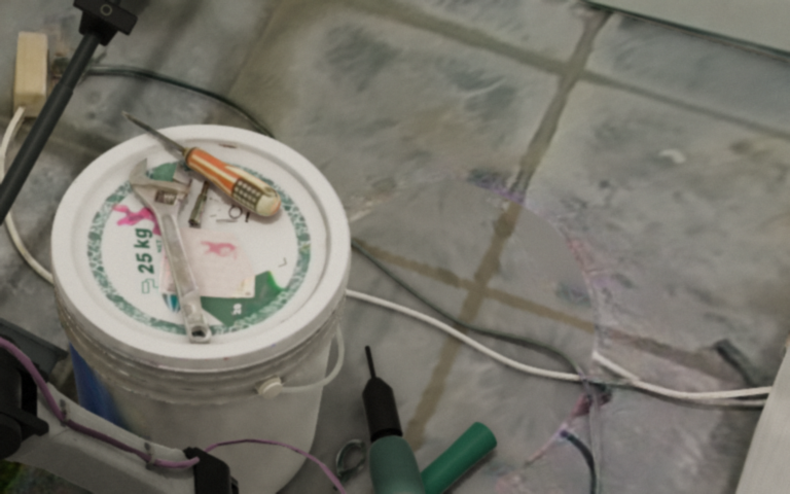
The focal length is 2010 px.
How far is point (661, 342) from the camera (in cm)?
244.3
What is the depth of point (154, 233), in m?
2.08
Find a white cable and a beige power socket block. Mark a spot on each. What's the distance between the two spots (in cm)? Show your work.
White cable: at (504, 360), depth ≈ 239.8 cm
Beige power socket block: at (27, 80), depth ≈ 254.7 cm
Gap in the image plane ≈ 69.1 cm
Depth gap = 254.7 − 239.8 = 14.9 cm
Straight-line distance = √(gap in the image plane² + depth gap²) = √(69.1² + 14.9²) = 70.7 cm
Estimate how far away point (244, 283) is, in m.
2.04
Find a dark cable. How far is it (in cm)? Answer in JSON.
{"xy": [596, 482], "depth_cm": 230.4}
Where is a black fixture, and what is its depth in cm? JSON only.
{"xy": [105, 13], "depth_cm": 228.1}
